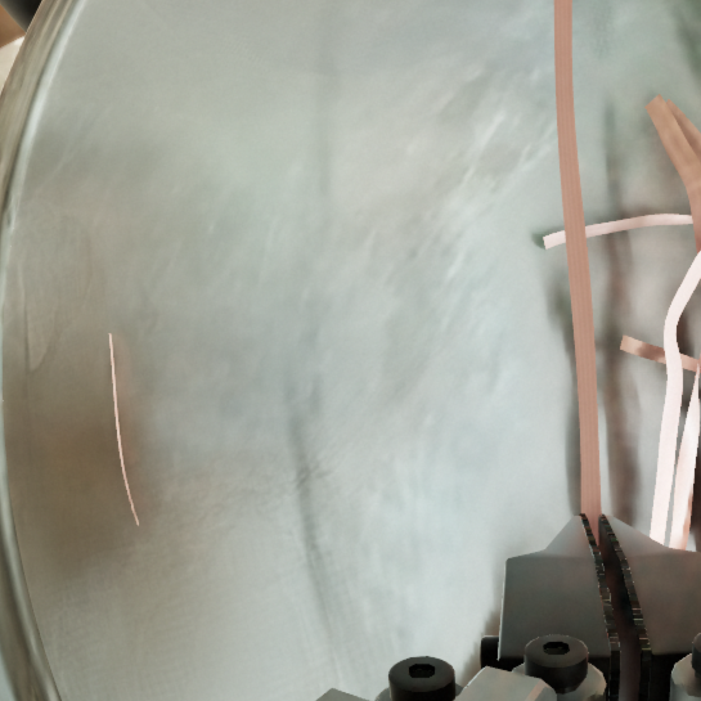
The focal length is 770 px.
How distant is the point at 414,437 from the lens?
0.705 ft

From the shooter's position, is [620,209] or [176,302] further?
[176,302]

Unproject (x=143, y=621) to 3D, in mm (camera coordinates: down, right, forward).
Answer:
(82, -66, 222)

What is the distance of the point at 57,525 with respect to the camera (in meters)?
0.238

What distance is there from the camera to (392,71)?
25.0cm

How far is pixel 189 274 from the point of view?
248 millimetres

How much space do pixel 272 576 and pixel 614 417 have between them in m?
0.107

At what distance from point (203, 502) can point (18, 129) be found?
0.171 metres

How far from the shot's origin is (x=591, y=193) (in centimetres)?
22.0

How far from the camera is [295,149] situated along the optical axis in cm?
25.1

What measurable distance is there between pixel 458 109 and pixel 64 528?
18.6cm

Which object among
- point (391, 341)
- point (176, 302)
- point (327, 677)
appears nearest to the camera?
point (327, 677)

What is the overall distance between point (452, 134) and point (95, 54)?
0.156m

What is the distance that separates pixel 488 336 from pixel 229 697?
13.1 centimetres

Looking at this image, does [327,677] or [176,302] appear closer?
[327,677]

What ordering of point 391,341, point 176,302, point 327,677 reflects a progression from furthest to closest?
point 176,302 > point 391,341 > point 327,677

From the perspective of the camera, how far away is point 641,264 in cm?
21.0

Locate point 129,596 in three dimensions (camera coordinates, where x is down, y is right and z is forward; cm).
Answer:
(7.5, -7.1, 22.6)

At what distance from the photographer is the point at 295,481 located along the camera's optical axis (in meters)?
0.221

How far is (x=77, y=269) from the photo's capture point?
0.261 metres

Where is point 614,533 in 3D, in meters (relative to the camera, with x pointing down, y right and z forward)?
(0.029, 0.040, 0.114)

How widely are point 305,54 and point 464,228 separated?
0.092 metres
